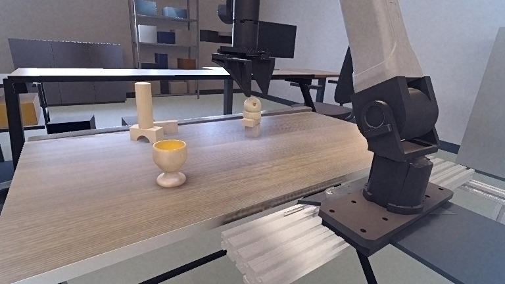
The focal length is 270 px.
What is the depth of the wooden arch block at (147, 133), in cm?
54.8
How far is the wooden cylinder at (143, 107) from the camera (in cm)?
54.6
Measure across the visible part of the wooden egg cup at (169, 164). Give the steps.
Physical span ≈ 7.2 cm
Edges: (169, 140), (169, 187)
Span in the image = 187 - 140 = 47 px
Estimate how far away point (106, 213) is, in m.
0.318
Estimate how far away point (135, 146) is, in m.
0.535
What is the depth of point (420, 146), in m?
0.322
